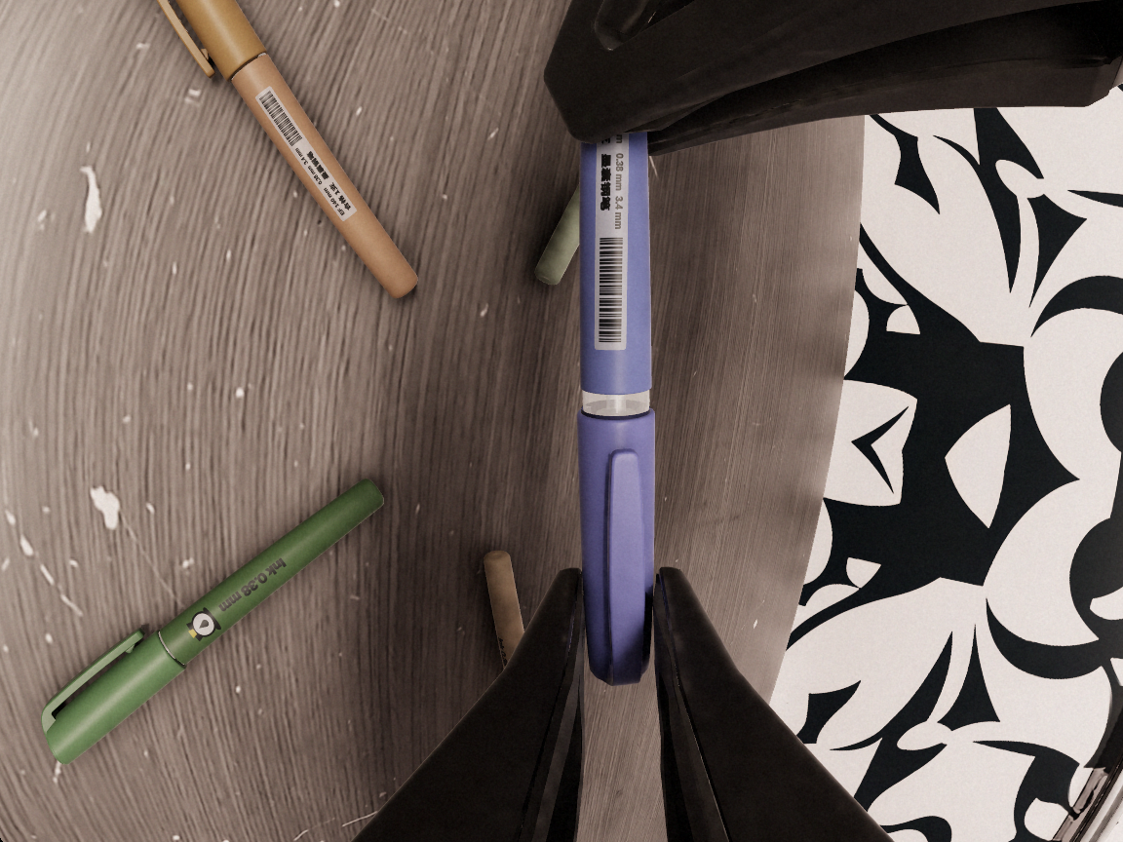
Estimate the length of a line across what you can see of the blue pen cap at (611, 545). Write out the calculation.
True span ≈ 1.3 cm
Opposite edges: (581, 545), (653, 545)
Span in pixels = 653 - 581 = 72 px
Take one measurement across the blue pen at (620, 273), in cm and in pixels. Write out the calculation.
True span ≈ 1.1 cm
Opposite edges: (579, 273), (649, 273)
Span in pixels = 649 - 579 = 70 px
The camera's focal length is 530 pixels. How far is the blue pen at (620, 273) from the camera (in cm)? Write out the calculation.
Distance from the camera = focal length * true span / span in pixels = 530 * 1.1 / 70 = 8.3 cm
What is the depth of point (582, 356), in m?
0.085
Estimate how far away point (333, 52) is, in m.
0.118
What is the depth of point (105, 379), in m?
0.086
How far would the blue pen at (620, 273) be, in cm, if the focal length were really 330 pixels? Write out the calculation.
Distance from the camera = focal length * true span / span in pixels = 330 * 1.1 / 70 = 5.2 cm
